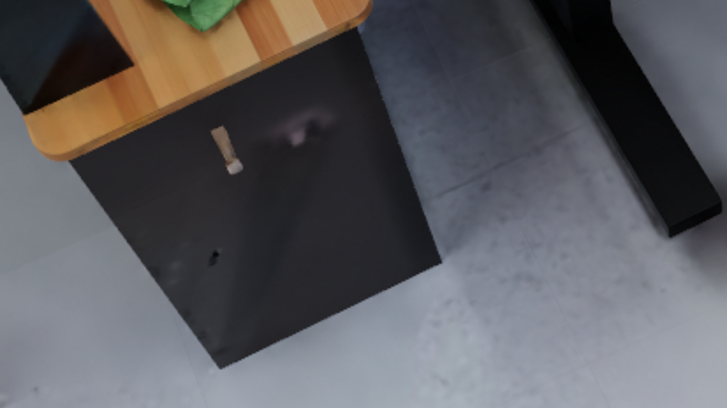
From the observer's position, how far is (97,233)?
208.6cm

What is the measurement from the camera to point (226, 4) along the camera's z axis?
147.0 cm

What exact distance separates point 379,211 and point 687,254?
1.175ft

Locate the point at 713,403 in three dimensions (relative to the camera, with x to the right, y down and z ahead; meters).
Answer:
(0.372, 0.213, 1.841)

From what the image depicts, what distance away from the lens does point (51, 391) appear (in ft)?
6.574

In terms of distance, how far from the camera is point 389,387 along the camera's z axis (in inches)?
75.74

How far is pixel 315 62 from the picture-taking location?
156.8cm

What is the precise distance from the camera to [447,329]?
1941 mm

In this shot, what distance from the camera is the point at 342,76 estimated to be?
1.602 m

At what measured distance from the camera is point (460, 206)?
200.8 cm

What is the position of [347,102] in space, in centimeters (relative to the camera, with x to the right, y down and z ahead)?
(-1.4, -9.4, 164.0)

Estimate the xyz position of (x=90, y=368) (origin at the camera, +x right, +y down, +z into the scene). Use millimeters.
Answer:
(-304, 185, 2007)

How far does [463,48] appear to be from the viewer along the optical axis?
6.902 feet
